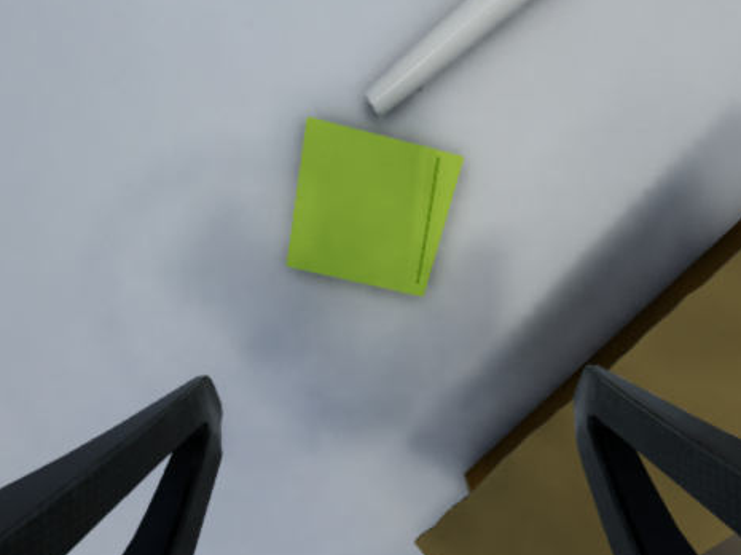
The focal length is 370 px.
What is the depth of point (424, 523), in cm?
28.6
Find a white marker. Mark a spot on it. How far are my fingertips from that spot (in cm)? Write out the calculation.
Where the fingertips would meet: at (392, 392), depth ≈ 9.7 cm
White marker: at (427, 61), depth ≈ 15.9 cm
Ahead = object depth − fingertip depth = 15.9 − 9.7 = 6.2 cm
Right of the fingertips ≈ 1.7 cm
Down from the fingertips ≈ -12.9 cm
Straight-line distance = √(ahead² + right² + down²) = √(6.2² + 1.7² + (-12.9)²) = 14.4 cm
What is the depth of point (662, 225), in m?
0.200
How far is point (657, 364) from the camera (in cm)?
14.0
